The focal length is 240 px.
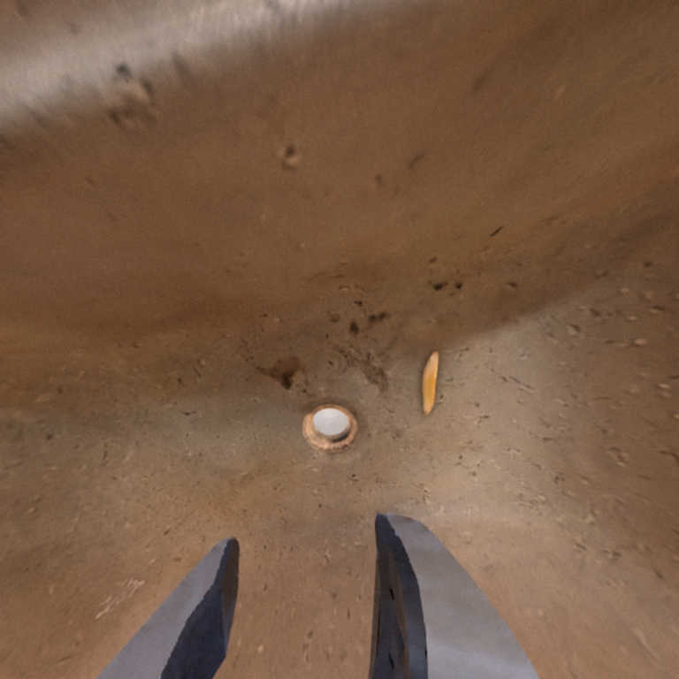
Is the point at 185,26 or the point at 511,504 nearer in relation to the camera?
the point at 185,26

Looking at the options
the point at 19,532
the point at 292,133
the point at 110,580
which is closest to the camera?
the point at 292,133

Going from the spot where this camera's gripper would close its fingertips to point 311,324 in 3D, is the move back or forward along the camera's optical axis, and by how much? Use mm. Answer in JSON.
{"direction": "forward", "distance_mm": 147}

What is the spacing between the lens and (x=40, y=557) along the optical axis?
0.647 ft

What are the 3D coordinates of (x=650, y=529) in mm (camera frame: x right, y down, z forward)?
(238, 145, 187)

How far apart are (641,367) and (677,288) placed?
0.055m

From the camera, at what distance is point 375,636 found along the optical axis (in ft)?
0.214

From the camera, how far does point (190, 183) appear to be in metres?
0.072

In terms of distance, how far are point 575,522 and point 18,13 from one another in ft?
1.320

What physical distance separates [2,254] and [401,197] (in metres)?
0.149

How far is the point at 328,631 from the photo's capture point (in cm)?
21.7

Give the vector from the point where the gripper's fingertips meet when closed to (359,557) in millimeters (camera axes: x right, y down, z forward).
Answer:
(32, 159, 174)

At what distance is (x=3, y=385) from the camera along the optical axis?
7.49 inches

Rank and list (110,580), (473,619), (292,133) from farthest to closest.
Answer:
(110,580) → (292,133) → (473,619)

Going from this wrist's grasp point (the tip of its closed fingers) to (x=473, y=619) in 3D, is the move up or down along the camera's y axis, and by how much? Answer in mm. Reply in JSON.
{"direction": "up", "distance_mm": 23}

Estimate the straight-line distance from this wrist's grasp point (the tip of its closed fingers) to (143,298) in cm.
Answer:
16.4

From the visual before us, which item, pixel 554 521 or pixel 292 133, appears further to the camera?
pixel 554 521

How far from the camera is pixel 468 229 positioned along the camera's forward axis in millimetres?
157

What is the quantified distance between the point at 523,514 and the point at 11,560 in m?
0.438

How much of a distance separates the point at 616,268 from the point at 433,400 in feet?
0.531

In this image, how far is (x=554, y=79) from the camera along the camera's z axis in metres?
0.065

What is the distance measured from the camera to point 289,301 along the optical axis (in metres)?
0.205

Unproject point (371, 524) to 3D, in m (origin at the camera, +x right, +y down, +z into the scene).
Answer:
(0.036, 0.205, 0.271)

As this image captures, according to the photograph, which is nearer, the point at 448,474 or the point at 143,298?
the point at 143,298

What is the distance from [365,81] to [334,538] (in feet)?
1.154

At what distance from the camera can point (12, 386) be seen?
0.194 m

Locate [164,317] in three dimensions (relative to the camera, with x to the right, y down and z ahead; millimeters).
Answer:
(-138, -17, 192)
